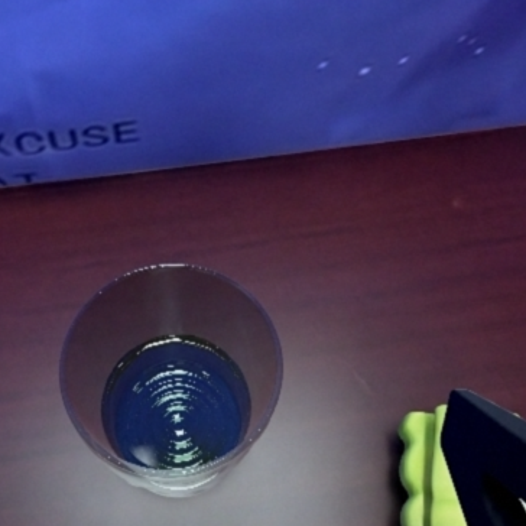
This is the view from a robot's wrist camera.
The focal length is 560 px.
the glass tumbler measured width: 3.2 inches
